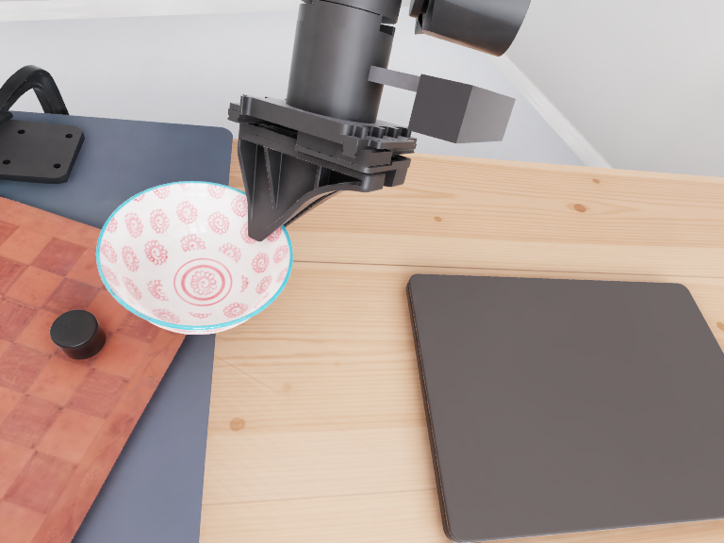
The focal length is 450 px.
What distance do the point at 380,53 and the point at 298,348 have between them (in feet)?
0.738

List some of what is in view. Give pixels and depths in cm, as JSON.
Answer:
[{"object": "white bowl", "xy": [193, 269], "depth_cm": 33.5}, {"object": "black cylinder", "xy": [73, 325], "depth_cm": 31.0}, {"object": "laptop", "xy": [622, 387], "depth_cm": 38.5}]

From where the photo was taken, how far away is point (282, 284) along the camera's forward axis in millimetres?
293

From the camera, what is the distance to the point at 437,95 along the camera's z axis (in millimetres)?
202

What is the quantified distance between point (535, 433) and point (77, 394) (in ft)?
1.101

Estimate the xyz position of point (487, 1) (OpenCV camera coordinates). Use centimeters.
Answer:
(6.5, -14.0, 23.3)

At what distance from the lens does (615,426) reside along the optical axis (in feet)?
1.192

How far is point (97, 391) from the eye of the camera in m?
0.313

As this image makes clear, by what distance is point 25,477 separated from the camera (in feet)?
0.914

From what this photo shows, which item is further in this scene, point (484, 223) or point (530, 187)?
point (530, 187)

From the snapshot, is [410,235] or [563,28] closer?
[410,235]

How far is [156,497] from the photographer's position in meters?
0.288

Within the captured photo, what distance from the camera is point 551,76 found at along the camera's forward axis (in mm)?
1861

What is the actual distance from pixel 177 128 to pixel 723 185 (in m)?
0.699

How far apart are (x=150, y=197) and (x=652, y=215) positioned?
0.552 m

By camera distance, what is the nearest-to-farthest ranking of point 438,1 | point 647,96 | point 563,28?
point 438,1
point 647,96
point 563,28

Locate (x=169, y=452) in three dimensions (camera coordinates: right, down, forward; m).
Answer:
(-0.130, 0.123, 0.303)

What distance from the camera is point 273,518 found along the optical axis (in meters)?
0.296
